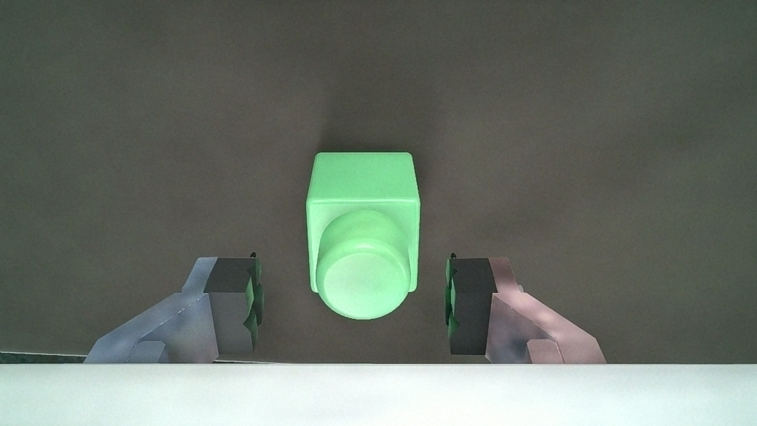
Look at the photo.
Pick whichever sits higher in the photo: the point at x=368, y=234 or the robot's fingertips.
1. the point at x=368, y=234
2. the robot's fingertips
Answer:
1. the point at x=368, y=234
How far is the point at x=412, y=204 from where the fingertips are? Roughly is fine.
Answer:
3 centimetres
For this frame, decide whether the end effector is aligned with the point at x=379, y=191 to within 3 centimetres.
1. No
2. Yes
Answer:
2. Yes
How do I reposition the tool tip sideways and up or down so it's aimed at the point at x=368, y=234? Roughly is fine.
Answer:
right 0 centimetres / up 1 centimetre
